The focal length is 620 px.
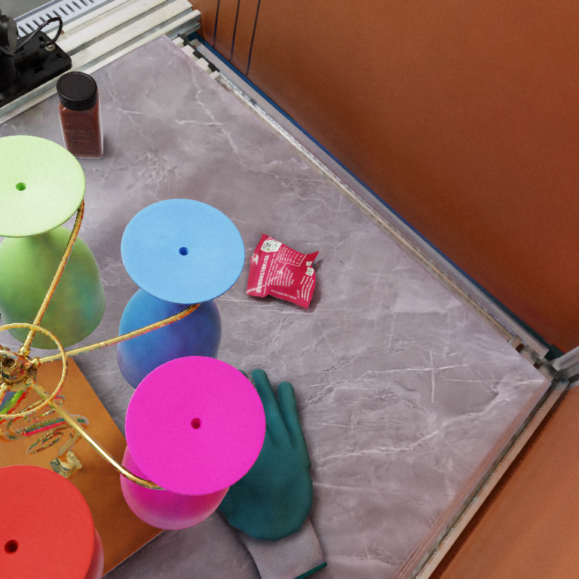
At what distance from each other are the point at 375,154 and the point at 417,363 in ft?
0.956

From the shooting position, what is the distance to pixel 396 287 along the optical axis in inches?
31.53

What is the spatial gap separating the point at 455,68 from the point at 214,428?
1.649 ft

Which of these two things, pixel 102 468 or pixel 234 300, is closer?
pixel 102 468

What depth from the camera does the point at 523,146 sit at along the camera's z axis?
66.7 centimetres

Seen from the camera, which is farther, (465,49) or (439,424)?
(439,424)

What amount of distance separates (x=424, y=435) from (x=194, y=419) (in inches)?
17.76

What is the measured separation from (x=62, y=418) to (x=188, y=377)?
18.8 centimetres

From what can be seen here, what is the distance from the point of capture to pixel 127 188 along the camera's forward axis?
0.782m

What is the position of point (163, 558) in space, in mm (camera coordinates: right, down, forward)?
(-124, 266, 616)

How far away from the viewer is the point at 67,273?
1.457 feet

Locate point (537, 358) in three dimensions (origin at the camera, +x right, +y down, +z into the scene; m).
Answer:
(0.325, 0.090, 0.816)

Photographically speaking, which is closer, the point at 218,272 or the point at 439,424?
the point at 218,272

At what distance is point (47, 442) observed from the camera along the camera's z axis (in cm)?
61.9

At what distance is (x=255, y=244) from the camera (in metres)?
0.785

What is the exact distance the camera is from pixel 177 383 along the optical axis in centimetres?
34.2

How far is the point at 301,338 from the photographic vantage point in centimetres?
74.4
